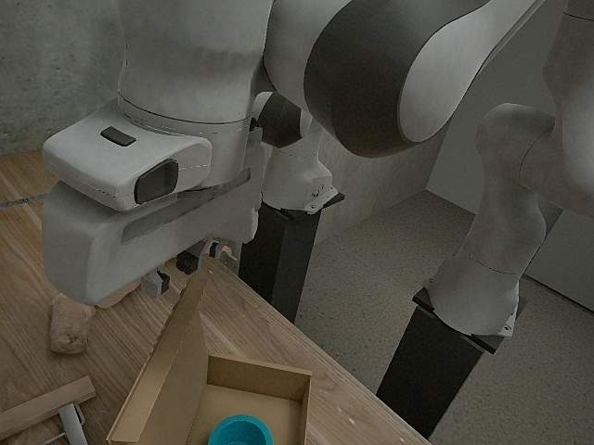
[request] depth of point <6, 82>
[reply] 92.7 cm
[request] I'd like the distance from the camera to point <266, 412>.
[reply] 55.4 cm
[request] hey which is further back, the wooden hanger at <0, 428> or the beige wrap at <78, 324>
[reply] the beige wrap
[request] Give the depth of point <388, 347> relative to the camera.
[reply] 180.2 cm
[request] Estimate the distance from the camera to point <369, 338>.
[reply] 182.4 cm
[request] Looking at this photo, is point <507, 438> or point <141, 168> farther from where the picture was taken?
[reply] point <507, 438>
[request] How far off is point <6, 334> from whoever took this picture?
[reply] 59.0 cm
